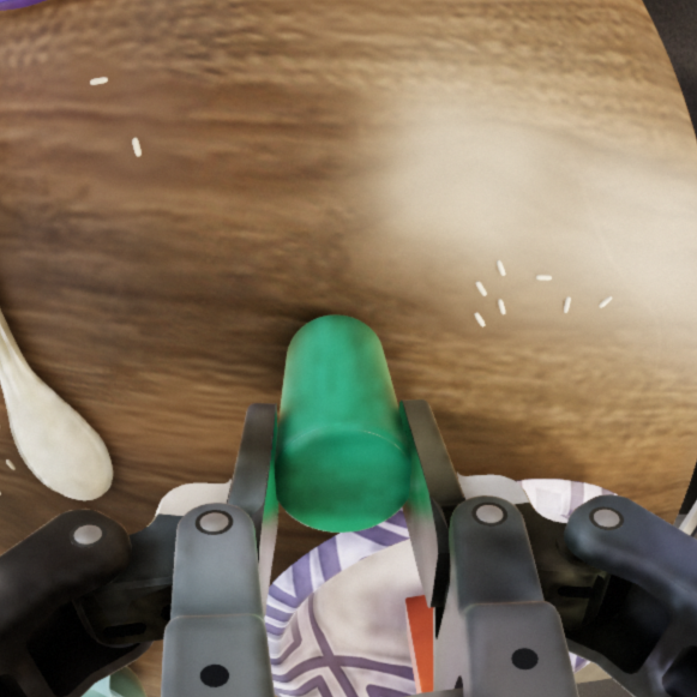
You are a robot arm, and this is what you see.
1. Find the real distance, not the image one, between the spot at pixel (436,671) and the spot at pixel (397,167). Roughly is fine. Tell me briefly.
roughly 5 inches
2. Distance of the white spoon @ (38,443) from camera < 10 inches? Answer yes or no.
Yes.
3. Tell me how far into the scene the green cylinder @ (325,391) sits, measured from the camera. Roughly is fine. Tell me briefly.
4 inches or so.
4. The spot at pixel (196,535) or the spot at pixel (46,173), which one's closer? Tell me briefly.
The spot at pixel (196,535) is the nearer one.
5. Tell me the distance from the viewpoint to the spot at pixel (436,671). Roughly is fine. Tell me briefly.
Roughly 3 inches from the viewpoint.
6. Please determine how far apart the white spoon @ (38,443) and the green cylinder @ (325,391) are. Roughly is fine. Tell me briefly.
The distance is about 4 inches.
